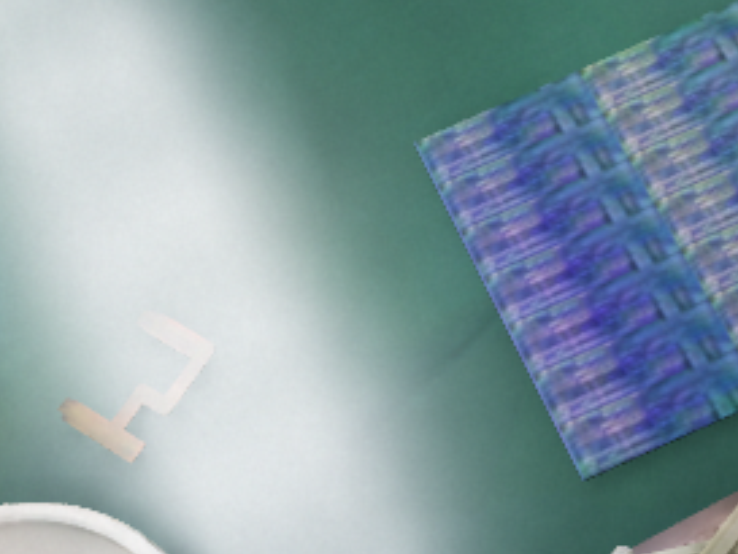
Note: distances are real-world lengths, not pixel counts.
The distance of the spot at <85, 301> from the spot at <414, 301> is about 82 mm.
The camera depth at the spot at <179, 414> is 412 mm.
The spot at <414, 301> sits 416 mm from the camera.
The spot at <33, 190> lies at roughly 447 mm from the camera.
Along the camera's viewing axis, the spot at <525, 1> is 448 mm out.
The spot at <85, 301> appears at a camera distance of 430 mm.
Between the spot at <525, 1> and the spot at <179, 414>, the distance is 138 mm.
